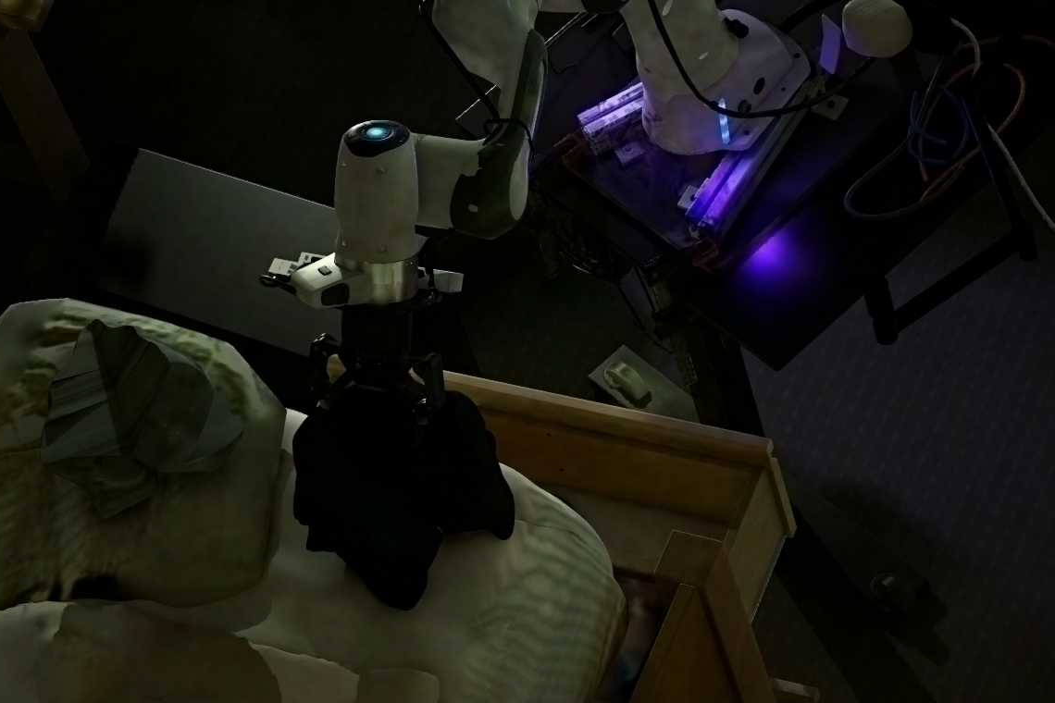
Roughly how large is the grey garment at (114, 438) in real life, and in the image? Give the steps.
True size: about 19.2 cm
Opposite edges: (74, 483), (188, 356)
Size in pixels = sqrt((188 - 74)^2 + (483 - 356)^2) = 171 px
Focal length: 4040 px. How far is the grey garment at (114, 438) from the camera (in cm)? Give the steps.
Distance from the camera = focal length * true size / size in pixels = 4040 * 19.2 / 171 = 453.6 cm
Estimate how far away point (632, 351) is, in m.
5.890
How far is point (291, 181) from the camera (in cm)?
626.0
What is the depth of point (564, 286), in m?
6.028
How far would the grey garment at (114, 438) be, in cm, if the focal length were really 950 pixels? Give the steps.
Distance from the camera = focal length * true size / size in pixels = 950 * 19.2 / 171 = 106.7 cm
